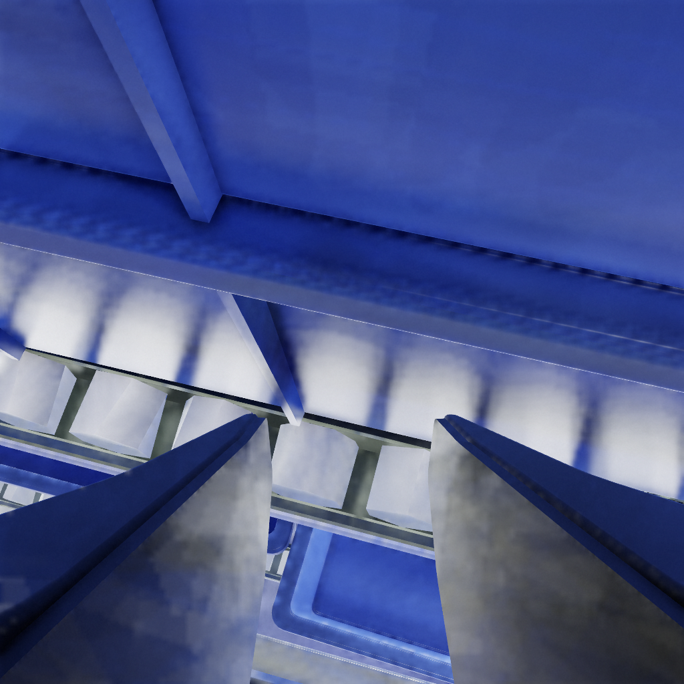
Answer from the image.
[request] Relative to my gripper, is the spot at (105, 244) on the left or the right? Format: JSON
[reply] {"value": "left"}
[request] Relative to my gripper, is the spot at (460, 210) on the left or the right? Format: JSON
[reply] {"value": "right"}
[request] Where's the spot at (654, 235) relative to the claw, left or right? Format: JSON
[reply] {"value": "right"}
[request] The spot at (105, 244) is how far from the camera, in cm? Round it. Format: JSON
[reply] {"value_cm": 14}
